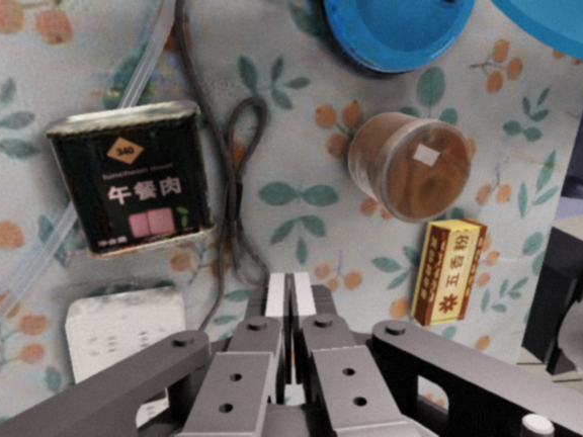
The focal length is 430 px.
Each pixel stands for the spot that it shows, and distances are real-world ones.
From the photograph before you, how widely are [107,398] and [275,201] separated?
0.991ft

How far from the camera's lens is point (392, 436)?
0.210 ft

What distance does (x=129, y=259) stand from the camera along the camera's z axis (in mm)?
363

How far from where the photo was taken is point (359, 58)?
343mm

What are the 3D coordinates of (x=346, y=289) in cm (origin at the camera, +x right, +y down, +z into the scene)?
(5.8, 7.4, 44.9)

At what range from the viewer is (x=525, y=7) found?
11.7 centimetres

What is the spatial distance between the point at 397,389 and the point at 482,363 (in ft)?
0.075

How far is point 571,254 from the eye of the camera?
0.644 m

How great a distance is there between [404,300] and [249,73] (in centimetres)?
29.8

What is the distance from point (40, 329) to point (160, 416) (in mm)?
307

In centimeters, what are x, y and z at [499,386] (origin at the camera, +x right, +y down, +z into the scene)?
(4.2, 3.4, 8.6)

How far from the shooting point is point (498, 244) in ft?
1.627

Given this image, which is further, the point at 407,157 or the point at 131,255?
the point at 131,255

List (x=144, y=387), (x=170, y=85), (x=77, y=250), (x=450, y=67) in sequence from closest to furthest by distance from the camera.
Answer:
(x=144, y=387) < (x=170, y=85) < (x=77, y=250) < (x=450, y=67)

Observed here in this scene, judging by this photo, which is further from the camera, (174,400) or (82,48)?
(82,48)

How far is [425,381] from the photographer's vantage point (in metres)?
0.548

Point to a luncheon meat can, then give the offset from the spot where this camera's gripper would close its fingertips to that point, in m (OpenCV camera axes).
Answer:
[129, 170], offset (-0.105, -0.062, 0.129)

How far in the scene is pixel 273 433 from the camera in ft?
0.255
